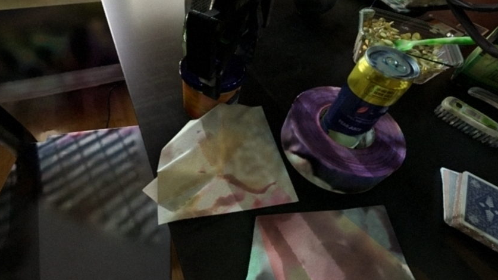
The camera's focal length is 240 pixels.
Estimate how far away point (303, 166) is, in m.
0.313
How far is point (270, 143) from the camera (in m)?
0.342
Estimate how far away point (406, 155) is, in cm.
36.7
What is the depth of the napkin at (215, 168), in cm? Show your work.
True span ≈ 12.6 cm
Opposite edges: (207, 113), (223, 213)
Apparent span = √((223 − 207)² + (213 − 113)²) = 101 px
Distance from the camera = focal length × true span ÷ apparent span = 240 × 12.6 ÷ 101 = 29.9 cm
